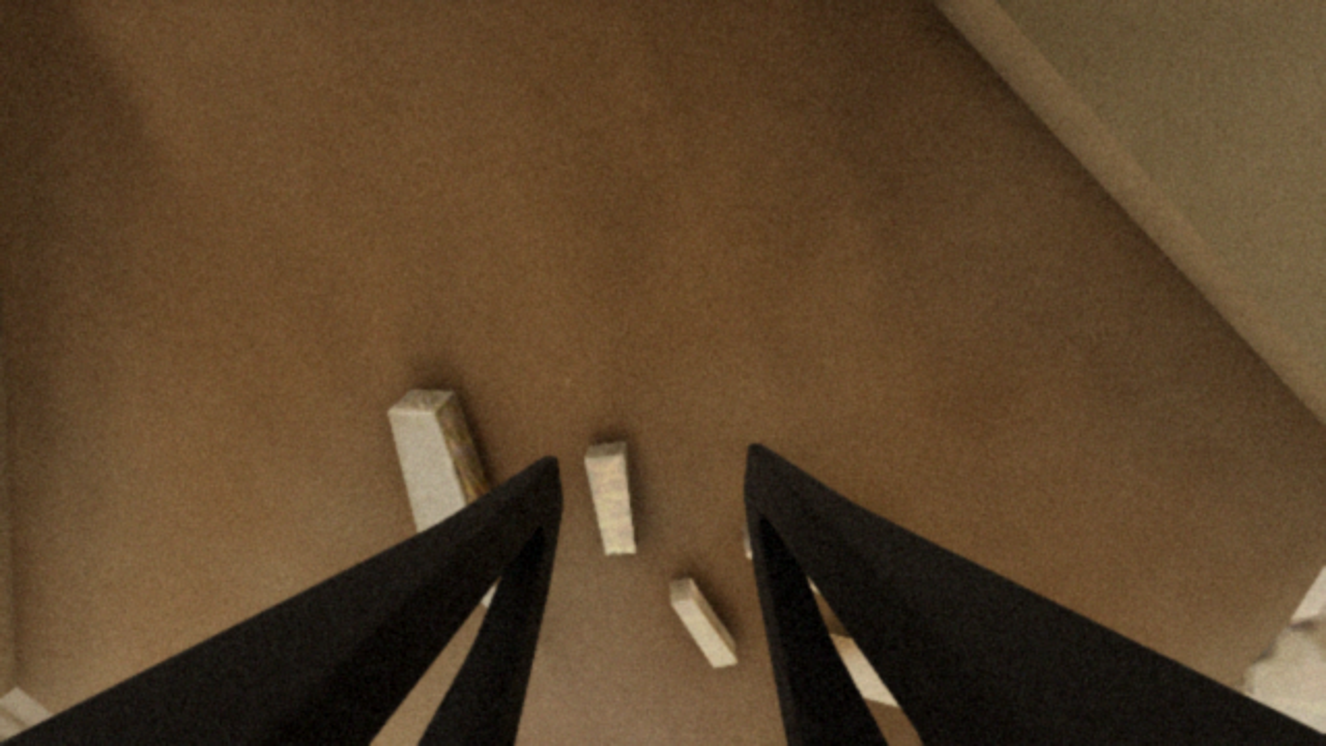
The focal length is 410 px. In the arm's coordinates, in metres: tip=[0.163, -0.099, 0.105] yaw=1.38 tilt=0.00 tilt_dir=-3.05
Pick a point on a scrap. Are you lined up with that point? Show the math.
Scrap: pixel (690, 595)
Going straight down, the gripper lands at: (655, 388)
Offset right in the image ≈ 0.013 m
Offset up in the image ≈ -0.085 m
Image right, in the arm's axes = (cos(yaw), sin(yaw)) = (cos(1.38), sin(1.38)) = (0.190, 0.982)
Image up, in the arm's axes = (-sin(yaw), cos(yaw)) = (-0.982, 0.190)
Move = offset right · image right + offset up · image up = 0.013 · (0.190, 0.982) + (-0.085) · (-0.982, 0.190) = (0.086, -0.003) m
New position = tip + move = (0.163, -0.099) + (0.086, -0.003) = (0.249, -0.102) m
Length of the move = √(0.086² + (-0.003)²) = 0.086 m
Lined up (within 0.02 m)? 0.086 ≥ 0.02, so no
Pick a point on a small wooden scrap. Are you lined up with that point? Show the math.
Small wooden scrap: pixel (603, 485)
Going straight down, the gripper lands at: (655, 388)
Offset right in the image ≈ -0.017 m
Offset up in the image ≈ -0.032 m
Image right, in the arm's axes = (cos(yaw), sin(yaw)) = (cos(1.38), sin(1.38)) = (0.190, 0.982)
Image up, in the arm's axes = (-sin(yaw), cos(yaw)) = (-0.982, 0.190)
Move = offset right · image right + offset up · image up = -0.017 · (0.190, 0.982) + (-0.032) · (-0.982, 0.190) = (0.028, -0.023) m
New position = tip + move = (0.163, -0.099) + (0.028, -0.023) = (0.191, -0.122) m
Length of the move = √(0.028² + (-0.023)²) = 0.036 m
Lined up (within 0.02 m)? 0.036 ≥ 0.02, so no
